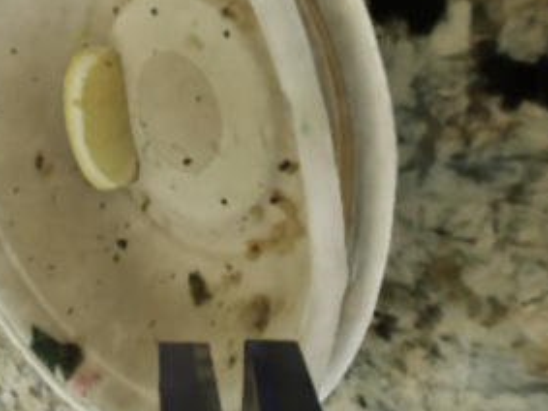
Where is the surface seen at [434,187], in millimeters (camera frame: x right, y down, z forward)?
(47, -4, 201)

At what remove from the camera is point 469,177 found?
0.639 feet

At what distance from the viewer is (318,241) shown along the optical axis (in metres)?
0.12

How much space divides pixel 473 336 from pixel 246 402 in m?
0.14

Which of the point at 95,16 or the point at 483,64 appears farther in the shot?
the point at 95,16

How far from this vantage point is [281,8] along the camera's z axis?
4.25 inches

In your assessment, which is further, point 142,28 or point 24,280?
point 24,280

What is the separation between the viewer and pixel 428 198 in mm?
202

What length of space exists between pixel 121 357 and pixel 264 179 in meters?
0.09

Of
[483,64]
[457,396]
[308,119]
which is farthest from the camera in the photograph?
[457,396]

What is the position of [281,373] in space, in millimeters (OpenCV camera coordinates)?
(1, 21, 77)

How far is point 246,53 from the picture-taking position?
0.627 feet

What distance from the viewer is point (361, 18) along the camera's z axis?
5.52 inches

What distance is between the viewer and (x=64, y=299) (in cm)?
24.7

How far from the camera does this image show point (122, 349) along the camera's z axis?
23.2 cm

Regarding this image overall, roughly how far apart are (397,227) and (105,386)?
12.0 centimetres
